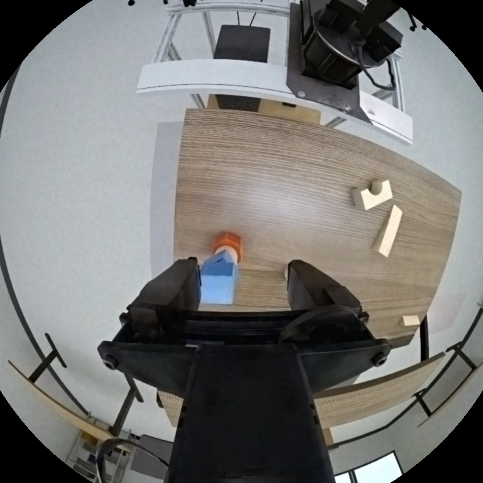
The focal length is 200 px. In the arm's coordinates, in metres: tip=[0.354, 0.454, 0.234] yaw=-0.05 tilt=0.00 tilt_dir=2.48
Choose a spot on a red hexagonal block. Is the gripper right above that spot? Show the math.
Red hexagonal block: at (229, 238)
Where the gripper would land: (243, 222)
Offset right in the picture ≈ -0.017 m
Offset up in the picture ≈ -0.015 m
Picture right, in the arm's axes = (cos(yaw), sin(yaw)) = (cos(-0.05), sin(-0.05)) = (0.999, -0.050)
Picture up, in the arm's axes = (-sin(yaw), cos(yaw)) = (0.050, 0.999)
Move = offset right × picture right + offset up × picture up = -0.017 × (0.999, -0.050) + (-0.015) × (0.050, 0.999) = (-0.018, -0.014) m
Target = tip + move = (0.354, 0.454) + (-0.018, -0.014) = (0.336, 0.440) m
Distance to move = √((-0.018)² + (-0.014)²) = 0.023 m
Lined up (within 0.02 m)? 0.023 ≥ 0.02, so no
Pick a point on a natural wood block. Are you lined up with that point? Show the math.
Natural wood block: at (395, 218)
Where the gripper would land: (243, 222)
Offset right in the picture ≈ 0.267 m
Offset up in the picture ≈ 0.016 m
Picture right, in the arm's axes = (cos(yaw), sin(yaw)) = (cos(-0.05), sin(-0.05)) = (0.999, -0.050)
Picture up, in the arm's axes = (-sin(yaw), cos(yaw)) = (0.050, 0.999)
Move = offset right × picture right + offset up × picture up = 0.267 × (0.999, -0.050) + 0.016 × (0.050, 0.999) = (0.268, 0.003) m
Target = tip + move = (0.354, 0.454) + (0.268, 0.003) = (0.622, 0.457) m
Distance to move = √(0.268² + 0.003²) = 0.268 m
Lined up (within 0.02 m)? 0.268 ≥ 0.02, so no
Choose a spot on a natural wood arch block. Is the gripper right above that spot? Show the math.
Natural wood arch block: at (368, 198)
Where the gripper would land: (243, 222)
Offset right in the picture ≈ 0.181 m
Offset up in the picture ≈ 0.045 m
Picture right, in the arm's axes = (cos(yaw), sin(yaw)) = (cos(-0.05), sin(-0.05)) = (0.999, -0.050)
Picture up, in the arm's axes = (-sin(yaw), cos(yaw)) = (0.050, 0.999)
Move = offset right × picture right + offset up × picture up = 0.181 × (0.999, -0.050) + 0.045 × (0.050, 0.999) = (0.183, 0.036) m
Target = tip + move = (0.354, 0.454) + (0.183, 0.036) = (0.537, 0.490) m
Distance to move = √(0.183² + 0.036²) = 0.187 m
Lined up (within 0.02 m)? 0.187 ≥ 0.02, so no
